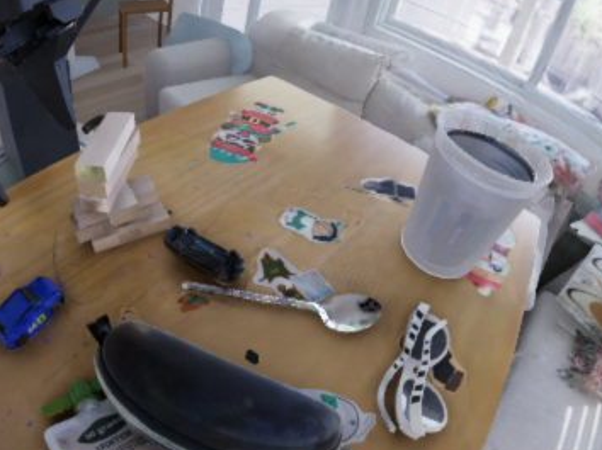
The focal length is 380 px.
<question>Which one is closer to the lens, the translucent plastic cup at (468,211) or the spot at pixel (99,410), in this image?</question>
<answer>the spot at pixel (99,410)</answer>
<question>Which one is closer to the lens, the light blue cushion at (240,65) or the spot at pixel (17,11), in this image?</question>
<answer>the spot at pixel (17,11)</answer>
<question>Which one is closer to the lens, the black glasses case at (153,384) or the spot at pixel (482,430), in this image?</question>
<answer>the black glasses case at (153,384)</answer>
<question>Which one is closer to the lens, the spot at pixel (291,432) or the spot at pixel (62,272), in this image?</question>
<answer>the spot at pixel (291,432)</answer>
